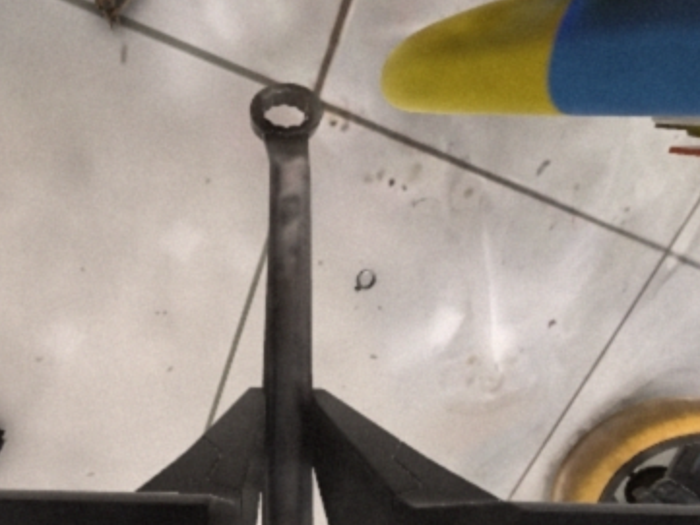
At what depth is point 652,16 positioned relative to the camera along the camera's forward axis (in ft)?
0.294

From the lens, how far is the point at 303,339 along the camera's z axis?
3.87 inches

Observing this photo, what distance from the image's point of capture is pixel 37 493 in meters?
0.026

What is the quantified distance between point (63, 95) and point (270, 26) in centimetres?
11.8

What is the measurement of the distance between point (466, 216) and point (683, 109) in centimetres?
22.9

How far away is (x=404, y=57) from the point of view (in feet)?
0.475

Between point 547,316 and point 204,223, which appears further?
point 547,316

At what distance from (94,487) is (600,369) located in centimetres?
51.9

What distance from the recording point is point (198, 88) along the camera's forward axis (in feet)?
0.651

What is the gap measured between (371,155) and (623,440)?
449mm

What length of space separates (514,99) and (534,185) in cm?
25.4

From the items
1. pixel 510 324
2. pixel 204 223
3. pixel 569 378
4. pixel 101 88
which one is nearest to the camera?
pixel 101 88

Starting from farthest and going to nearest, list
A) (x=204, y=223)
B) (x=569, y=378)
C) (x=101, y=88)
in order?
(x=569, y=378) > (x=204, y=223) > (x=101, y=88)

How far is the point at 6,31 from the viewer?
0.146 meters

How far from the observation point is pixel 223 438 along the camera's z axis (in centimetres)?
6.5

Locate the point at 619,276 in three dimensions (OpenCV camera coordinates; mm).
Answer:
(236, 18, 448)

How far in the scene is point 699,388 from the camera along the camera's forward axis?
24.31 inches

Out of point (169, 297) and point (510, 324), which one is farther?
point (510, 324)

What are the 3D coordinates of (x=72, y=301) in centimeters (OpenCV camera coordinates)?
(-17.3, 2.4, 18.9)

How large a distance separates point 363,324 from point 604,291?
26.2cm

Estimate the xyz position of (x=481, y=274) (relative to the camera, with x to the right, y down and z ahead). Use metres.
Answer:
(0.095, 0.013, 0.355)

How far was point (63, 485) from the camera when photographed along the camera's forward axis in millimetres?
216

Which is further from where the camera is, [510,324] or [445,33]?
[510,324]
